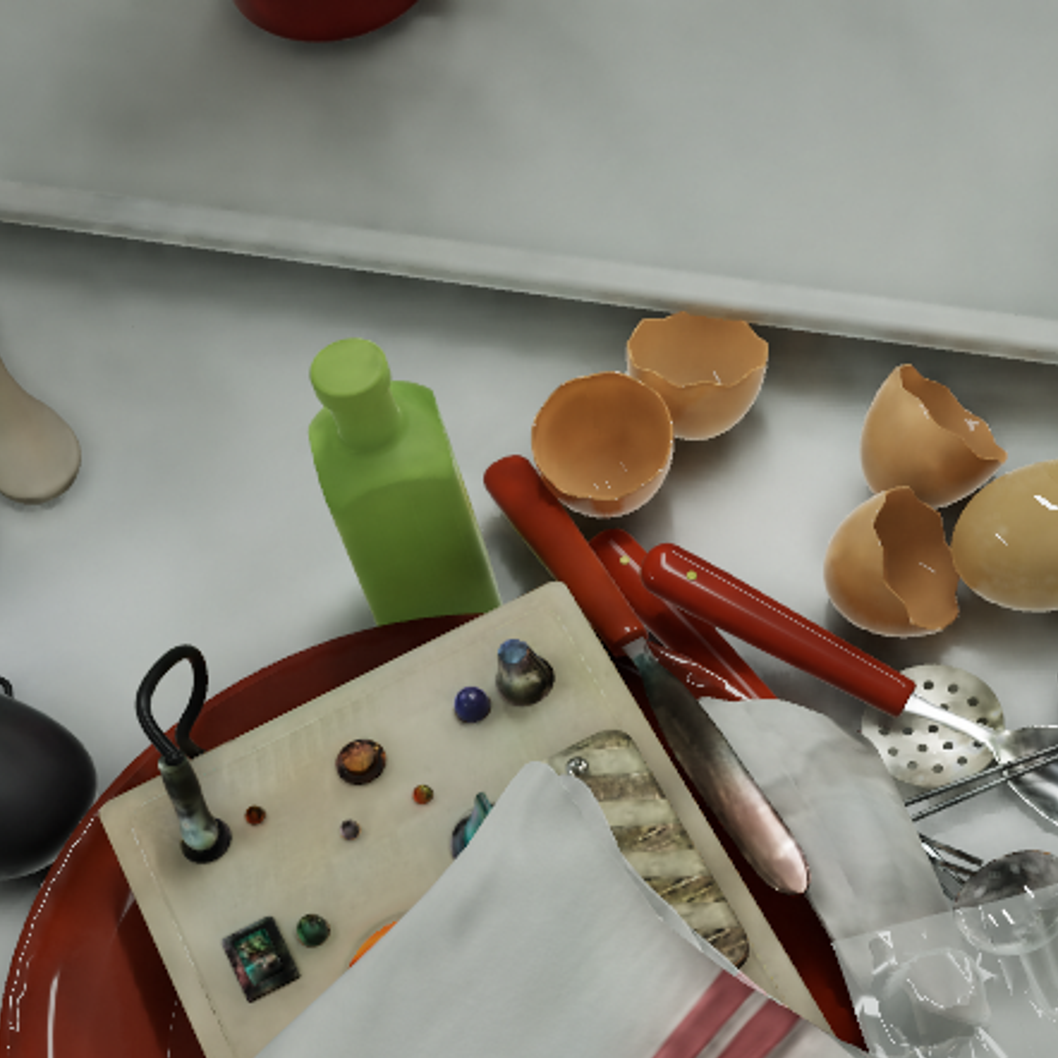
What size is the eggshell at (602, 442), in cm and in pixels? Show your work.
Real size ≈ 4.6 cm
Edges: (602, 371), (602, 516)
Apparent size = 516 - 371 = 145 px
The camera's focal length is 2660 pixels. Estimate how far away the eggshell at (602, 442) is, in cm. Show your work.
Distance from the camera = focal length × real size / apparent size = 2660 × 4.6 / 145 = 84.4 cm
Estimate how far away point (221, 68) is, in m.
0.959
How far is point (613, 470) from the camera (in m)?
0.852
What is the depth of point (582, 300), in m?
0.861
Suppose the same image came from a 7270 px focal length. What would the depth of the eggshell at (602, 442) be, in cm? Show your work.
Distance from the camera = focal length × real size / apparent size = 7270 × 4.6 / 145 = 230.6 cm
